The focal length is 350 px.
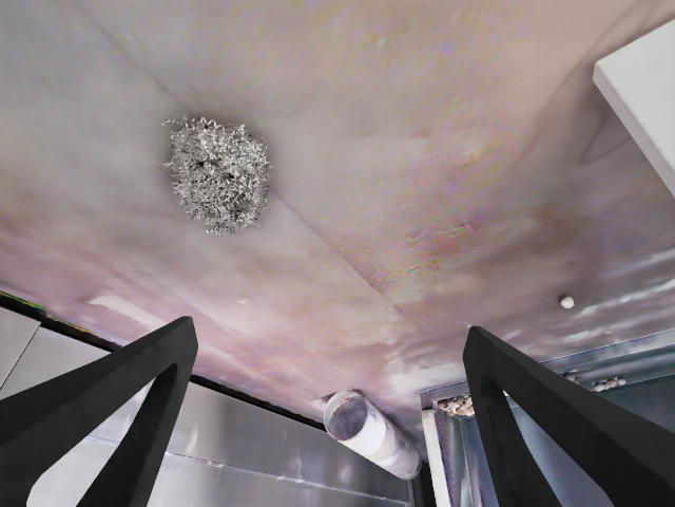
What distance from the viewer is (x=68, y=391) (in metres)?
0.066

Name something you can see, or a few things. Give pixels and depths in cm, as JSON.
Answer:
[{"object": "pipe", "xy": [378, 433], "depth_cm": 45.7}]

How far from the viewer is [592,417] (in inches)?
2.50

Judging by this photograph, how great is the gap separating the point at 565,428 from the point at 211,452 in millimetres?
406

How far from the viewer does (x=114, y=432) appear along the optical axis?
313 millimetres

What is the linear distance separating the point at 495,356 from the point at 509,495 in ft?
0.110

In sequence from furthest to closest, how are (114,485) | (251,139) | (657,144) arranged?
(251,139) > (657,144) > (114,485)

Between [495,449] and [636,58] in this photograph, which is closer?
[495,449]

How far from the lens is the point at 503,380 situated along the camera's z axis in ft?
0.298

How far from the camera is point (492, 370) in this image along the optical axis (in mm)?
97

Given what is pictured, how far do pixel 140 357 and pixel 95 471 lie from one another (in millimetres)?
316

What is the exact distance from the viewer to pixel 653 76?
0.142 meters

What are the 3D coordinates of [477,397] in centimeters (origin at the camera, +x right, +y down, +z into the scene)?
(4.2, 4.3, 10.6)

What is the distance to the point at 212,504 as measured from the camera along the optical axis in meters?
0.374

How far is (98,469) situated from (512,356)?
369 mm

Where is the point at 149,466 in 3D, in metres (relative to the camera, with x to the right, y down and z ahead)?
(-0.049, 0.055, 0.091)

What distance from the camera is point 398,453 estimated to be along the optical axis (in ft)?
1.726

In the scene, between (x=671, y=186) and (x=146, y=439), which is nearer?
(x=146, y=439)
